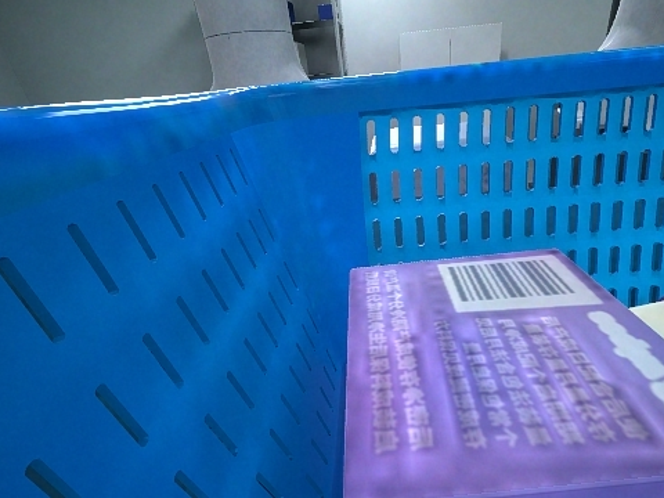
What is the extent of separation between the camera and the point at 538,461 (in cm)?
4.6

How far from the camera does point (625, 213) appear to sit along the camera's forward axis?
11.0 centimetres

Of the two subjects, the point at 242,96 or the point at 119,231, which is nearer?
the point at 119,231

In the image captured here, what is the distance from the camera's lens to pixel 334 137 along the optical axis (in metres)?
0.114

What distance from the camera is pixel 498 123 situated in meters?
0.108

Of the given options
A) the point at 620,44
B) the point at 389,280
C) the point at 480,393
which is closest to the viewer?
the point at 480,393

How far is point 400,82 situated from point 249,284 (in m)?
0.078

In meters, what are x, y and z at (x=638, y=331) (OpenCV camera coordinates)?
(0.063, 0.017, 0.064)

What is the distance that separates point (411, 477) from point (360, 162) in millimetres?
91

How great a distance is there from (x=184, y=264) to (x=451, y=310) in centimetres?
5.7

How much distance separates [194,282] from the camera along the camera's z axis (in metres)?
0.060

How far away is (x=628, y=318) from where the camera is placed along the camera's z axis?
0.067m

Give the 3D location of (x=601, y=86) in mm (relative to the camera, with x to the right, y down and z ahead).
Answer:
(85, -52, 100)

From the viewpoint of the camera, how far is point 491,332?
7.1 cm

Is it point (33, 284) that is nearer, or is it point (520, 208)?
point (33, 284)

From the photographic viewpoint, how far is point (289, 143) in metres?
0.112

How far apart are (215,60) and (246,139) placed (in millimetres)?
425
